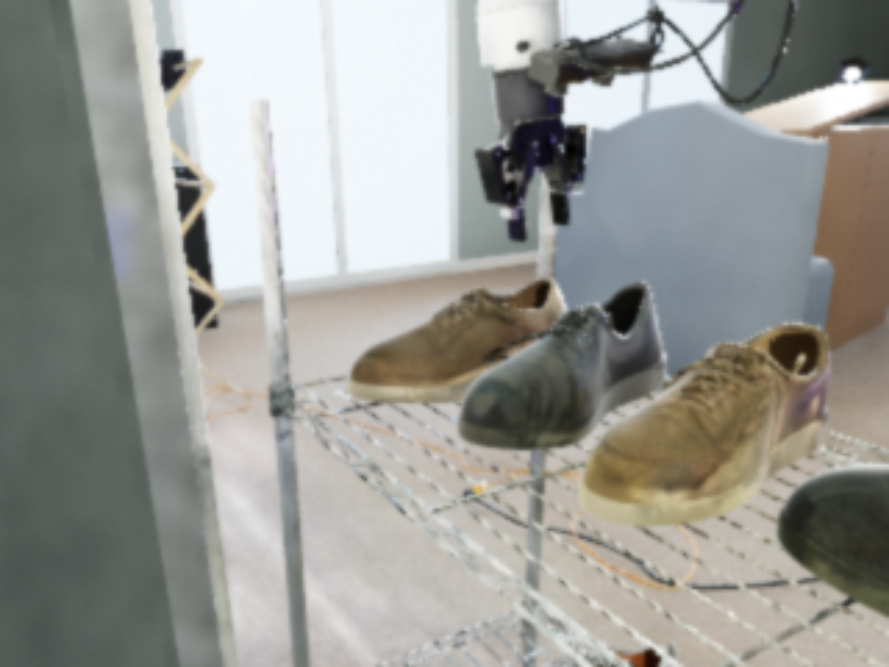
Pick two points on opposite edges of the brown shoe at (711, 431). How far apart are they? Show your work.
Actual size ≈ 10.9 cm
Opposite edges: (672, 379), (758, 493)
Size in pixels = sqrt((758 - 672)^2 + (493 - 379)^2) = 143 px
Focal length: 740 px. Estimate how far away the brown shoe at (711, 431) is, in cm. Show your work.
Depth = focal length * actual size / size in pixels = 740 * 10.9 / 143 = 56.4 cm
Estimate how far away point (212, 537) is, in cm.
104.3
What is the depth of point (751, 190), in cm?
207.3
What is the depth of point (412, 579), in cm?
150.0
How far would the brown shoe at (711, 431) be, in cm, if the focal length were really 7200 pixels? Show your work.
Depth = focal length * actual size / size in pixels = 7200 * 10.9 / 143 = 548.8 cm
